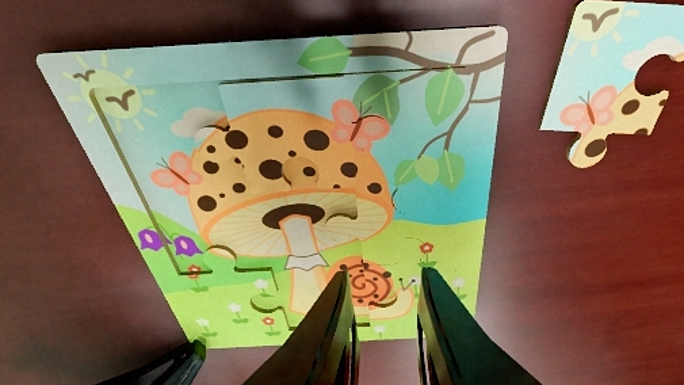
Estimate the distance from the camera to pixel <634, 21>. Reply in plain English.
=> That's 0.095 m.
How far is pixel <218, 23> from where the picture was taken? Reply in plain English.
=> Pixel <218, 23> sits about 0.114 m away.
Does the mushroom puzzle board located at <144, 92> sit beyond the 0.06 m mark from the camera? Write 1 for yes and 0 for no.
=> 1
Range to pixel <23, 282>? Reply in plain English.
=> I'd estimate 0.183 m.
does pixel <12, 111> sit further than 0.3 m away from the lens
Write 1 for yes and 0 for no.
=> 0
What's the z-distance of pixel <625, 111> from the camera? Reply in plain English.
=> The depth is 0.109 m.
Determine whether pixel <523, 168> is positioned at a distance of less than 0.076 m from the camera. Write 1 for yes and 0 for no.
=> 0
what depth is pixel <58, 25> at
Reply in plain English.
=> Looks like 0.120 m.
